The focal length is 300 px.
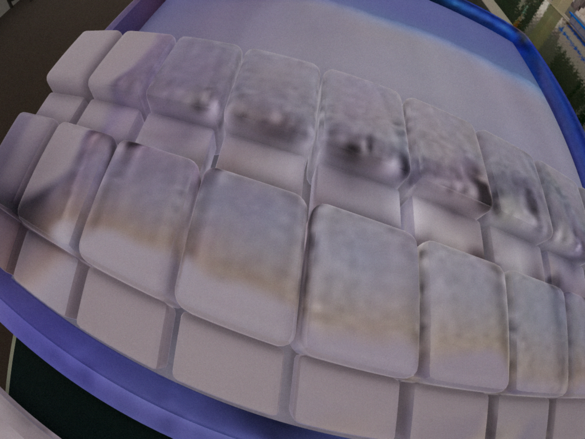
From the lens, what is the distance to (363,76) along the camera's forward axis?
0.17 metres

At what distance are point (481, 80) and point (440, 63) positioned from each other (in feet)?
0.13

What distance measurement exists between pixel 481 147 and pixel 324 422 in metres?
0.13

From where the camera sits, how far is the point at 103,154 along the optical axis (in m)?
0.10

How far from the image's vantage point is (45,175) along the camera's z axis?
8.7 centimetres

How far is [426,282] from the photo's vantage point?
0.292ft

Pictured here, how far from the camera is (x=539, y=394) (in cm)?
7.3

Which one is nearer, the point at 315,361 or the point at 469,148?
the point at 315,361

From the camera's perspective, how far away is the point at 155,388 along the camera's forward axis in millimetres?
89

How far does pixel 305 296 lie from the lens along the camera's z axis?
8.5 centimetres

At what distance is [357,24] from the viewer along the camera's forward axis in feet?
0.65

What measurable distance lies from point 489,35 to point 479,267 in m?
0.30

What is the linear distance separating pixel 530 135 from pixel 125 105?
0.26 m

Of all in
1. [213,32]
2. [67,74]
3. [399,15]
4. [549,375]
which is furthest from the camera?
[399,15]

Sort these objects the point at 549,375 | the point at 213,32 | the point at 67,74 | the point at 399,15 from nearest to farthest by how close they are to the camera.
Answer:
the point at 549,375 → the point at 67,74 → the point at 213,32 → the point at 399,15

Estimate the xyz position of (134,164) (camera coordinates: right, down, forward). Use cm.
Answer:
(-5.4, -1.9, 9.3)

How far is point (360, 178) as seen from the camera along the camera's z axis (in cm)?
11.2

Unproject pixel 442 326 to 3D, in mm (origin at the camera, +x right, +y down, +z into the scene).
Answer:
(46, 33, 81)

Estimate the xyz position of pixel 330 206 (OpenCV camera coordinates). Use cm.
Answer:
(1.2, -0.4, 9.6)

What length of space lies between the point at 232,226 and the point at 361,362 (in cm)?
5.4

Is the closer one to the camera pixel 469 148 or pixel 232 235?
pixel 232 235

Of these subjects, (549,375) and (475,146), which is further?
(475,146)

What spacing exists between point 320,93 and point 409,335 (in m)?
0.10
